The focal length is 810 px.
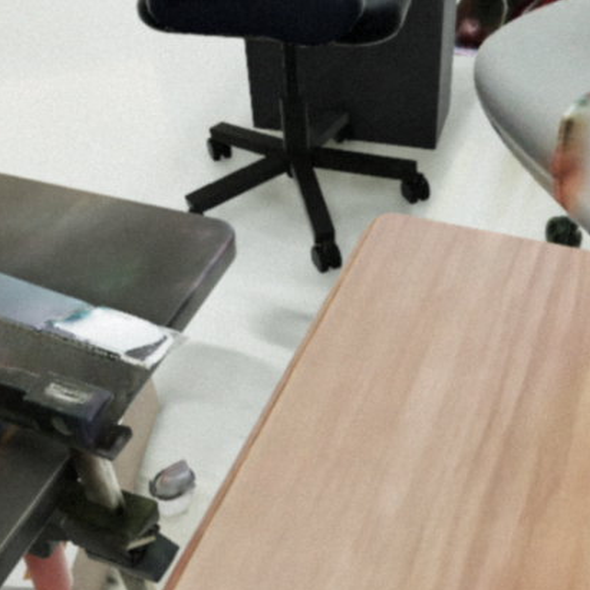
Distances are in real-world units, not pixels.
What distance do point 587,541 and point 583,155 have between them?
2.055ft

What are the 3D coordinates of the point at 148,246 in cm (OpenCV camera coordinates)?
(-8.4, -2.8, 47.4)

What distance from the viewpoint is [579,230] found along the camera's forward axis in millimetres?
1515

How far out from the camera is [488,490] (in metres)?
0.30

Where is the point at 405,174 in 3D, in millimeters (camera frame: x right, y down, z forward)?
(232, -251, 1663)

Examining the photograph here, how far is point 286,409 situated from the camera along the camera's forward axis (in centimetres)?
33.1

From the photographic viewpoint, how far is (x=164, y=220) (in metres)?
0.49

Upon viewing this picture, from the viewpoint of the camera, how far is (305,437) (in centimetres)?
32.0

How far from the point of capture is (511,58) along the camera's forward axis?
95.9 centimetres

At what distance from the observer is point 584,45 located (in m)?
0.95

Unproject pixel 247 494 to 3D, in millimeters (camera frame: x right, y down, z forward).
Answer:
(-17, 74, 302)

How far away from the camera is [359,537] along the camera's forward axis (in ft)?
0.94

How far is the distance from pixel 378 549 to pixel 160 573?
0.15 metres

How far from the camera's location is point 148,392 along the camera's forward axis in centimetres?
125.7
